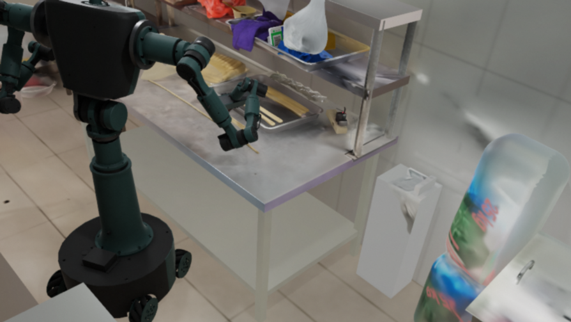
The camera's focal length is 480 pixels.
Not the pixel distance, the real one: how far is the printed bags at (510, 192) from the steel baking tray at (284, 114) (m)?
approx. 1.10 m
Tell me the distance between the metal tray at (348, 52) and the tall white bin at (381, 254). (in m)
approx. 0.98 m
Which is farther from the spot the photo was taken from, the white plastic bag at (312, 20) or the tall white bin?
the tall white bin
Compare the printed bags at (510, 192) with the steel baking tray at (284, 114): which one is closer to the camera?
the printed bags
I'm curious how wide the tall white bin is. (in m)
approx. 0.31 m
